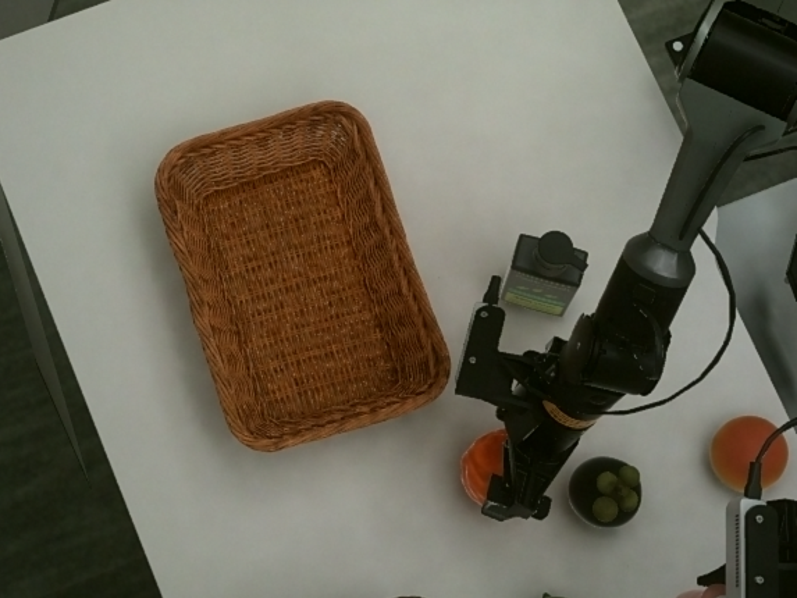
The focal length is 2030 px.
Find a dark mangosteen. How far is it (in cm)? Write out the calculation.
Location: (608, 493)
Edge pixels: (567, 492), (642, 492)
Span in pixels = 642 - 567 = 75 px
True span ≈ 6.5 cm
Depth = focal length * true span / span in pixels = 2030 * 6.5 / 75 = 175.9 cm
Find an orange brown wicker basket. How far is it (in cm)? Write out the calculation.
Location: (214, 312)
Edge pixels: (251, 121), (351, 430)
Span in pixels = sqrt((351 - 251)^2 + (430 - 121)^2) = 325 px
True span ≈ 29.8 cm
Depth = focal length * true span / span in pixels = 2030 * 29.8 / 325 = 186.1 cm
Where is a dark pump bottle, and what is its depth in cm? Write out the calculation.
Location: (561, 264)
Edge pixels: (510, 259), (581, 282)
Span in pixels = sqrt((581 - 510)^2 + (282 - 259)^2) = 75 px
True span ≈ 6.4 cm
Depth = focal length * true span / span in pixels = 2030 * 6.4 / 75 = 173.2 cm
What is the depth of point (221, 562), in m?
1.789
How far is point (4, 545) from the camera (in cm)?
253.6
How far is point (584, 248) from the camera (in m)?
1.879
